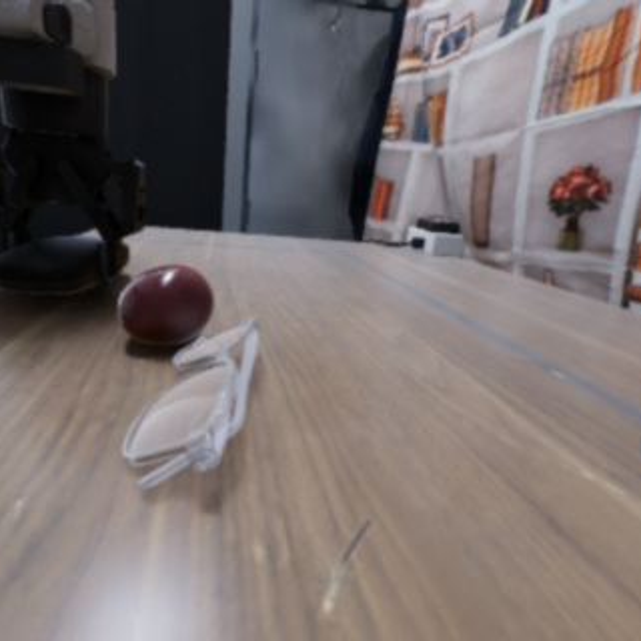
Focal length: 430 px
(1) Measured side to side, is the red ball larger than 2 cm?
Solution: yes
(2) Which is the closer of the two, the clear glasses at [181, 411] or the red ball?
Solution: the clear glasses
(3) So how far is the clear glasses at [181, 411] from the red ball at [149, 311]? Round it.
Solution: 10 cm
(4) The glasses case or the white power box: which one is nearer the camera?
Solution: the glasses case
